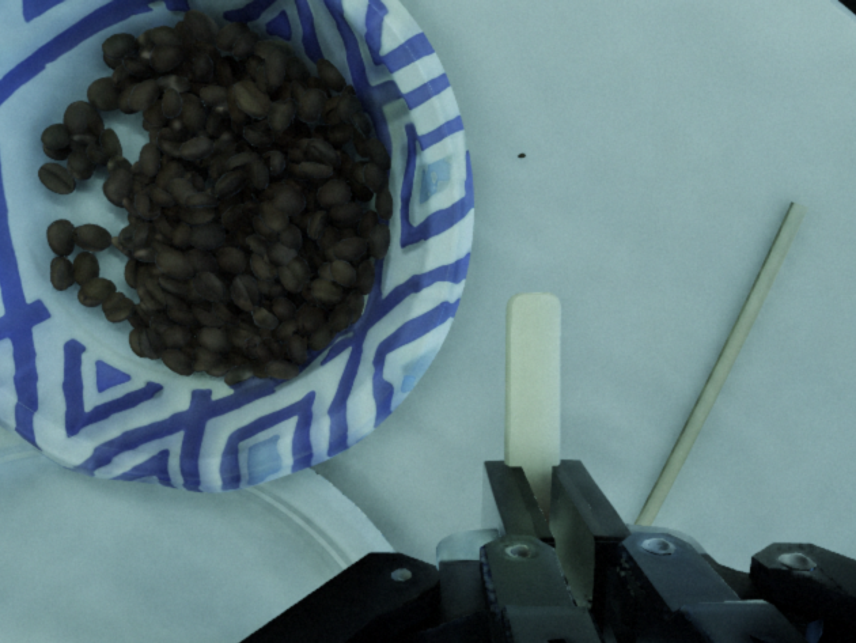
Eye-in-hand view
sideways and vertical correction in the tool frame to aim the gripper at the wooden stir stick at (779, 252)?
Right by 9.4 cm and up by 4.0 cm
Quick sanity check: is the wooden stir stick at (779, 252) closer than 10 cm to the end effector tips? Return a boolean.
False
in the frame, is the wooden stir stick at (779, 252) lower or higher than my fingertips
Higher
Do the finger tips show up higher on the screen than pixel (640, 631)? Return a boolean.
True
